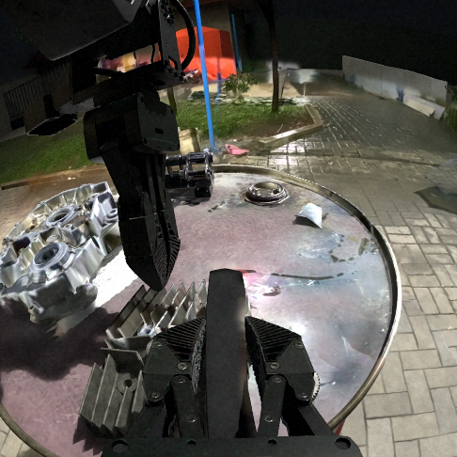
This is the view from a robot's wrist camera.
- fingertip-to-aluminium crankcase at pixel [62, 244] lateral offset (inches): 8.2 to the left
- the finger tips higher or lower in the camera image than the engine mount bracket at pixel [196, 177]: lower
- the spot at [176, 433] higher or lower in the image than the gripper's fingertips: lower
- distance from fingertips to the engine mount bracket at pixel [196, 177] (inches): 15.3
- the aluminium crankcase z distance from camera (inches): 13.6
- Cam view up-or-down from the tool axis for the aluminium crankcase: up
